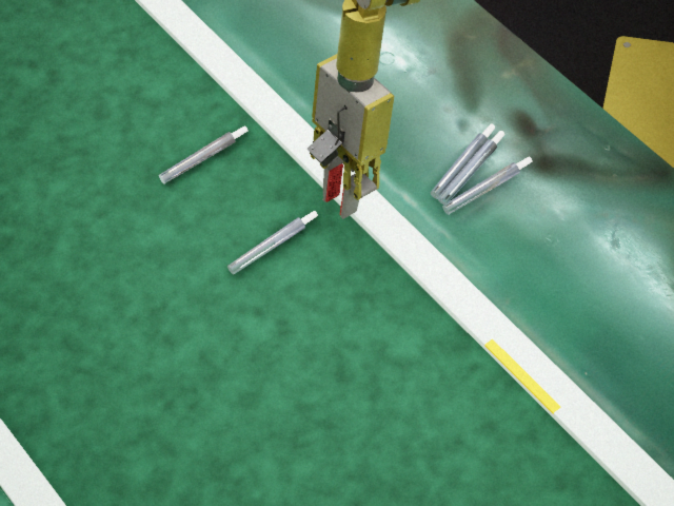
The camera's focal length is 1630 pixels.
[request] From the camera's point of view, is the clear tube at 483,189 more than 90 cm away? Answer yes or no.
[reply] yes
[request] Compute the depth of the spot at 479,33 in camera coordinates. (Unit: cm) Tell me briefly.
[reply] 222 cm, roughly.
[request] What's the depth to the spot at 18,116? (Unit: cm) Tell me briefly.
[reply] Estimated at 220 cm.
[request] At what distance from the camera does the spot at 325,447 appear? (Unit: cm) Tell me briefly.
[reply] Roughly 187 cm from the viewpoint.
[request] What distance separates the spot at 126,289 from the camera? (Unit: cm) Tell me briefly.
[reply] That's 202 cm.
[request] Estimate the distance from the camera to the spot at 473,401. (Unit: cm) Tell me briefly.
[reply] Approximately 189 cm.
